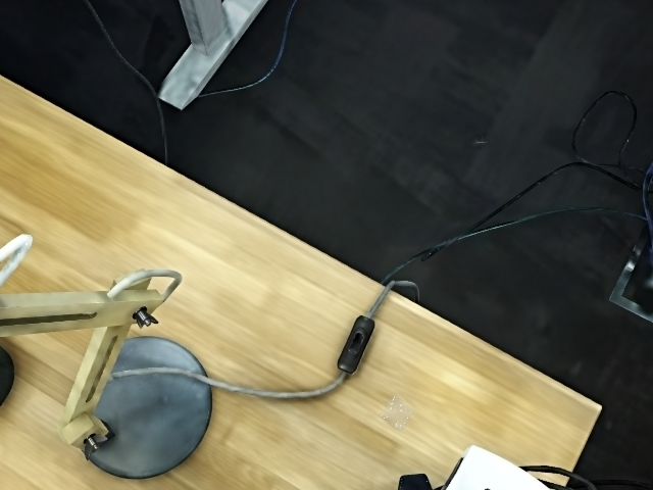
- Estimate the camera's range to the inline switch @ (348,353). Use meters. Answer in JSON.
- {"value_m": 0.83}
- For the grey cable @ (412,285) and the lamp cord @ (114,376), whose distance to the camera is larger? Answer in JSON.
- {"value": "grey cable"}
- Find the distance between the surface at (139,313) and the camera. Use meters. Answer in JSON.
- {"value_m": 0.63}
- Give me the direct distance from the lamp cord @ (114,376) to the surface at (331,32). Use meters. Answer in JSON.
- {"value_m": 1.30}
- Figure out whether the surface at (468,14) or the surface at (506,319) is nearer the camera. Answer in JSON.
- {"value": "surface at (506,319)"}
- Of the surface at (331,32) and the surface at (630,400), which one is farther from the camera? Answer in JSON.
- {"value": "surface at (331,32)"}
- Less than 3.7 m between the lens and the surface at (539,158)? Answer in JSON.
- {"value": true}
